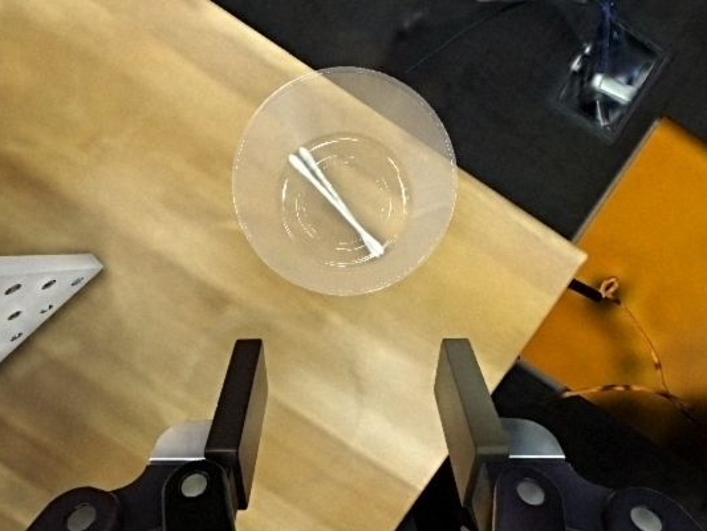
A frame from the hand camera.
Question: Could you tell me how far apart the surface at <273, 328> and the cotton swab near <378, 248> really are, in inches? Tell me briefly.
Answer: Roughly 3.2 inches in a straight line.

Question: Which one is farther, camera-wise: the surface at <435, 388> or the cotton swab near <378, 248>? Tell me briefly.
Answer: Looks like the cotton swab near <378, 248>.

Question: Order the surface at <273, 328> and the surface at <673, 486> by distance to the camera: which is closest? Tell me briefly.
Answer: The nearer one is the surface at <273, 328>.

